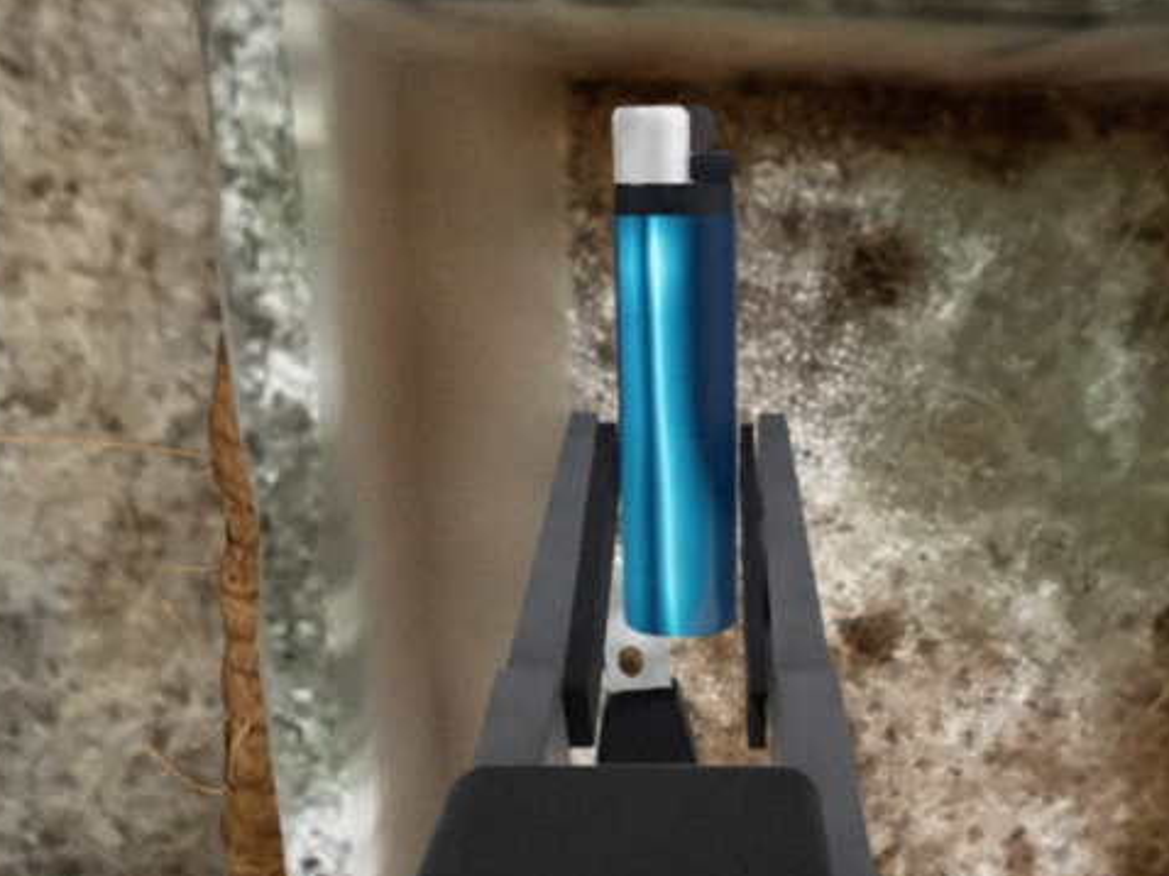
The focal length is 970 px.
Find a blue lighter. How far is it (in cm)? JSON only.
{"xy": [678, 184], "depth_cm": 13.5}
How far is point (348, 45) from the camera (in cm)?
16.4
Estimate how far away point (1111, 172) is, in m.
0.202
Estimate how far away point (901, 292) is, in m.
0.206
